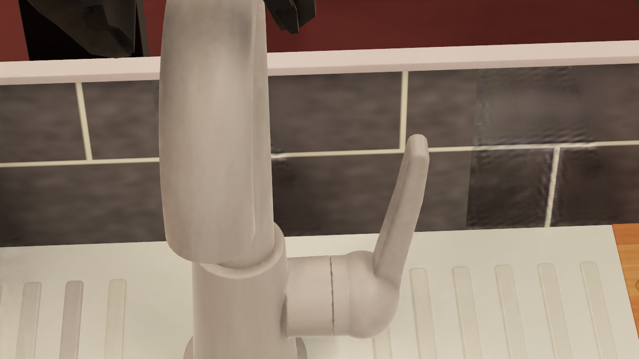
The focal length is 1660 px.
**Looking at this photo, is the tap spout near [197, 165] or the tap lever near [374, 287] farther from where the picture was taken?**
tap lever

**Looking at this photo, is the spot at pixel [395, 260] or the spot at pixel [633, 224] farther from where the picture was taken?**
spot at pixel [633, 224]

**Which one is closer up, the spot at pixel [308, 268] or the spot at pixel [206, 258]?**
spot at pixel [206, 258]

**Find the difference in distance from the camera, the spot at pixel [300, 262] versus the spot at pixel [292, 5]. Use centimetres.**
18.9

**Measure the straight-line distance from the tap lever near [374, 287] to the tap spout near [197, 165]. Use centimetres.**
16.9

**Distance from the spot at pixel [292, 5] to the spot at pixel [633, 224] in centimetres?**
32.0

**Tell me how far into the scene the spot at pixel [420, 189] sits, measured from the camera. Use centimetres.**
58.3

